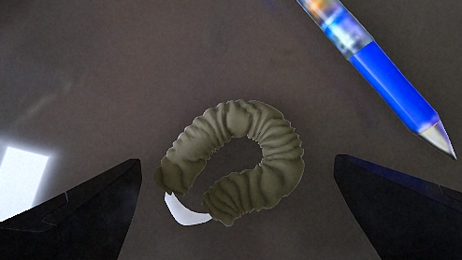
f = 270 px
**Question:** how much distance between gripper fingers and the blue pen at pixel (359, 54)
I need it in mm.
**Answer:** 73 millimeters

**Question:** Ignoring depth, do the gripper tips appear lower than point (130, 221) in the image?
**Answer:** no

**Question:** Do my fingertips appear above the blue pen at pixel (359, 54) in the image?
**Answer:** no

